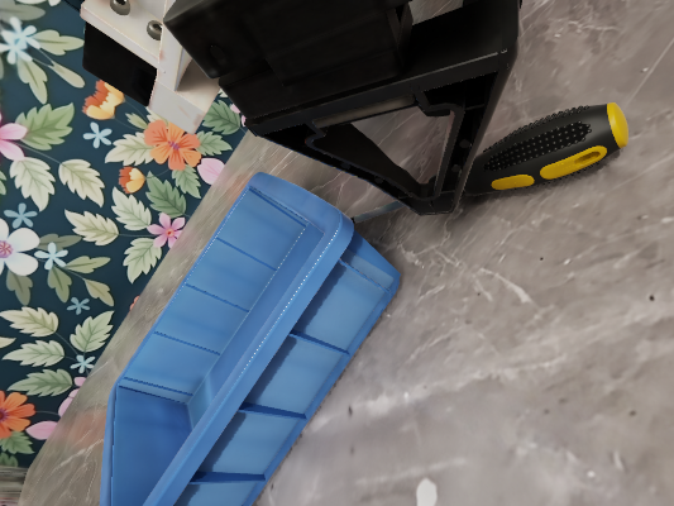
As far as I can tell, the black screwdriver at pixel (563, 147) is 5.4 in from the camera.
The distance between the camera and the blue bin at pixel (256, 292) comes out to 11.0 in.
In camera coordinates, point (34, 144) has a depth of 18.4 in.
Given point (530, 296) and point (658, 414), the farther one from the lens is point (530, 296).
